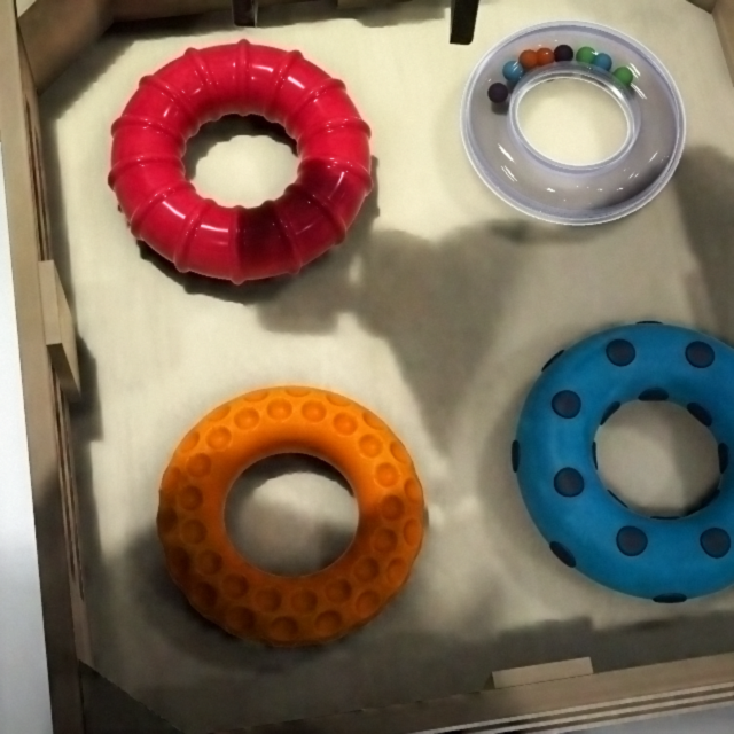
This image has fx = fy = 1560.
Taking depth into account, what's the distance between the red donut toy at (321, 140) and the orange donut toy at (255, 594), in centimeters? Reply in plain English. I get 16.6 cm.
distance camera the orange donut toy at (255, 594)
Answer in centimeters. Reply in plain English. The camera is 49.2 cm from the orange donut toy at (255, 594).
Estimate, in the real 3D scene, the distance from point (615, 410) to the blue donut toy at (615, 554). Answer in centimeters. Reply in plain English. That's roughly 5.5 cm.
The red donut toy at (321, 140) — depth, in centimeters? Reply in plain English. The red donut toy at (321, 140) sits about 55.4 cm away.
